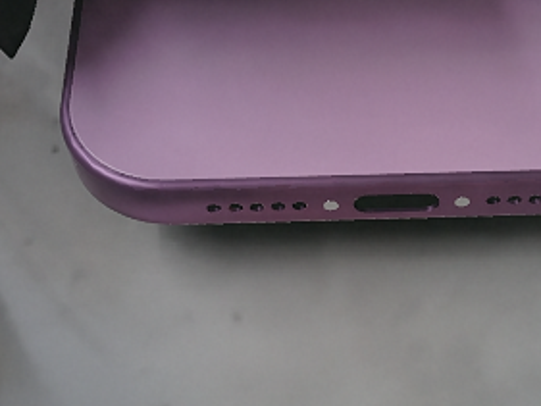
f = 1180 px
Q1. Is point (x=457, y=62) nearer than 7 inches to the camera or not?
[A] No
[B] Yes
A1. [B]

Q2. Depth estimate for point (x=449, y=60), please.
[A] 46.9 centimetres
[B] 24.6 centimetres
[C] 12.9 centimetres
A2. [C]

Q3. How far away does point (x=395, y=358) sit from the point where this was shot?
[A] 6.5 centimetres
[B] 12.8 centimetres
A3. [B]

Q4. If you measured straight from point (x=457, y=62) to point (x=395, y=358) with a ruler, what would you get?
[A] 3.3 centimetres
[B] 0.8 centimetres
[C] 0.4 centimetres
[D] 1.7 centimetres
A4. [A]

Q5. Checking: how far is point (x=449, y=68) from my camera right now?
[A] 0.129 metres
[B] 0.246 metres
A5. [A]

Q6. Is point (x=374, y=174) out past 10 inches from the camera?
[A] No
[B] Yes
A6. [A]

